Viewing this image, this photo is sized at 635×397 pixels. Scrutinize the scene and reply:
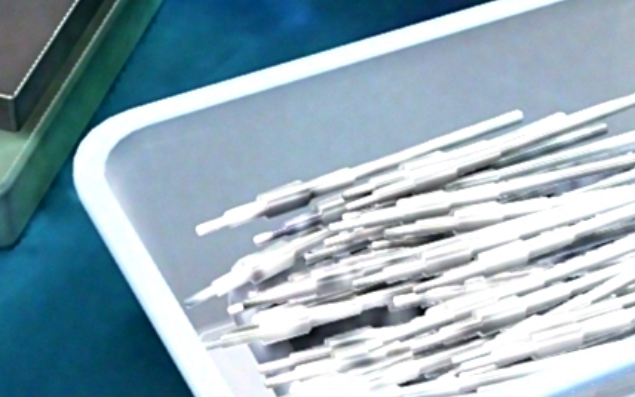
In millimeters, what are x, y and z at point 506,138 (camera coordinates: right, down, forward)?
(52, -17, 536)

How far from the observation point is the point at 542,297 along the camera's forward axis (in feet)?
1.634

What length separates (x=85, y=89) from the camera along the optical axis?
58.9cm

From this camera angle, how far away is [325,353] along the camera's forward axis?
503mm

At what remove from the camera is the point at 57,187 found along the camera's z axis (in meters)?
0.579

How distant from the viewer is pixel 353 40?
630 millimetres

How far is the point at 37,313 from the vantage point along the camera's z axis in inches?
21.38

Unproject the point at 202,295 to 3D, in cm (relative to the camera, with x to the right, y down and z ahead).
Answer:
(-3.0, 2.6, 51.8)

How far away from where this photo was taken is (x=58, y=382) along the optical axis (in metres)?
0.525

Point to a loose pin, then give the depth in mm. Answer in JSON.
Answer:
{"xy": [451, 307], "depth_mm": 493}

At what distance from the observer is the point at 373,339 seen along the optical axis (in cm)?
50.3

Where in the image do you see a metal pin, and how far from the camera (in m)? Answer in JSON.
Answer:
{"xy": [442, 199], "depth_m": 0.513}
